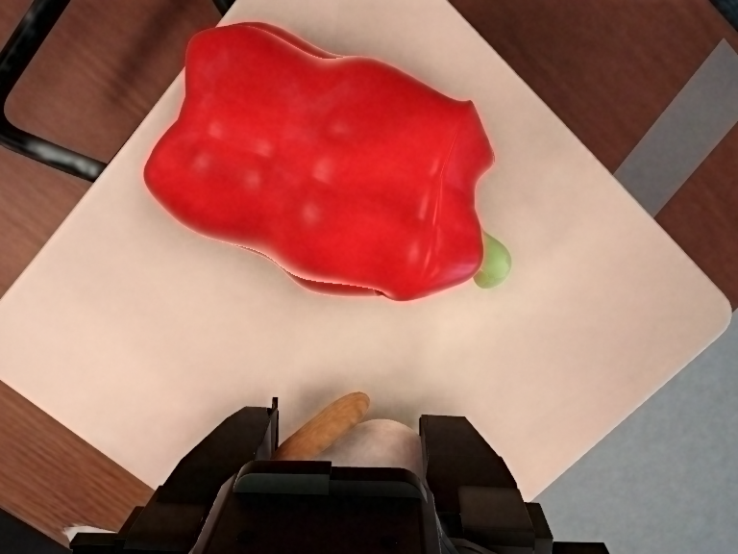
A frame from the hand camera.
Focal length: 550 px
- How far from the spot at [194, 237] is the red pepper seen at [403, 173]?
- Just about 7.0 centimetres.
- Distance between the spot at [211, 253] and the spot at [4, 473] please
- It's about 22.5 centimetres.
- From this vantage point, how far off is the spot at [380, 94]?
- Estimated at 9.0 centimetres.
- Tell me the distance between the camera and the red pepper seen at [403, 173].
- Depth: 9.1 centimetres.
